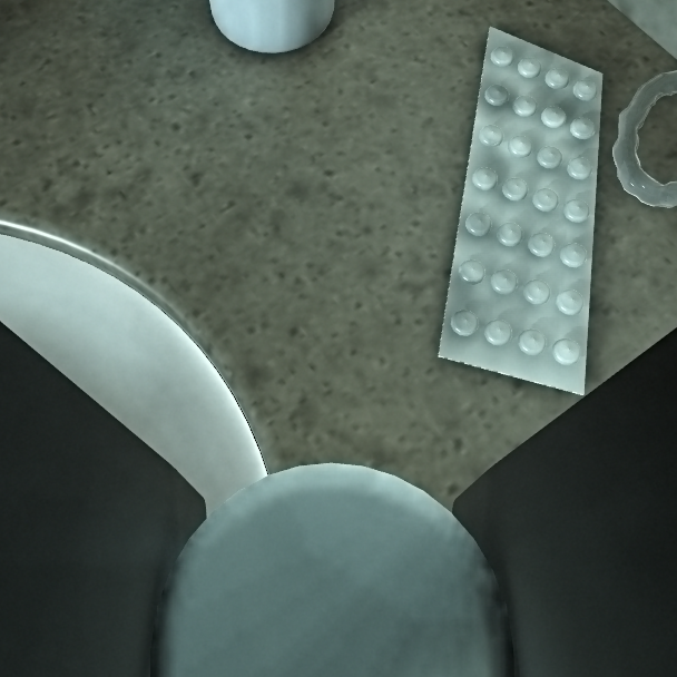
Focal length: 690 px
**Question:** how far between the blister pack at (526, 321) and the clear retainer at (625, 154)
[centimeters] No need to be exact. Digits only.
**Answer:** 8

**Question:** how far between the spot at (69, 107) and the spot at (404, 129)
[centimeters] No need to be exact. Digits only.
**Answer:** 14

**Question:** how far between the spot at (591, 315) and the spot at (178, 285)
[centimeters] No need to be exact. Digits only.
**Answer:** 15

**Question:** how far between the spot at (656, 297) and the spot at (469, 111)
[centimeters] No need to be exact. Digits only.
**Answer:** 10

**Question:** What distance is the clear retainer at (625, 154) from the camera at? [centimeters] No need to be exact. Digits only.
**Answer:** 27

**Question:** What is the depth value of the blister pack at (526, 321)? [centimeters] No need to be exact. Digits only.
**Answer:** 25

